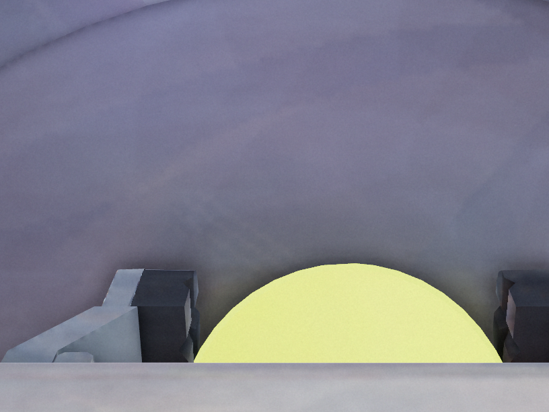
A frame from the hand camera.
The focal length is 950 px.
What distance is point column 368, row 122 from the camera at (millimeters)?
178 mm
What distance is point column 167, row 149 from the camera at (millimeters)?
182 mm
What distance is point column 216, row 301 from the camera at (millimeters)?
194 mm
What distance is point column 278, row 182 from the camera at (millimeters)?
183 mm
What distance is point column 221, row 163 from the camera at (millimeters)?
182 mm
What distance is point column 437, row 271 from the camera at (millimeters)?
189 mm
